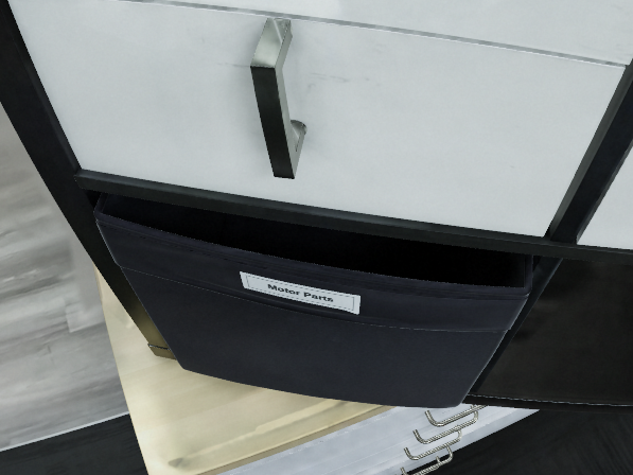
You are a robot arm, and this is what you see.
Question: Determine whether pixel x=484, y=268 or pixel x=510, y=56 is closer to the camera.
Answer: Pixel x=510, y=56.

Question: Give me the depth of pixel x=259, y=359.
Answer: 25.6 in.

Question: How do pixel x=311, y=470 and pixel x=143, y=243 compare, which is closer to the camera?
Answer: Pixel x=143, y=243.

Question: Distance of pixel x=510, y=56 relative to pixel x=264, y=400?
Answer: 22.7 in.

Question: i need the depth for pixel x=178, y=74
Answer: 13.7 in.

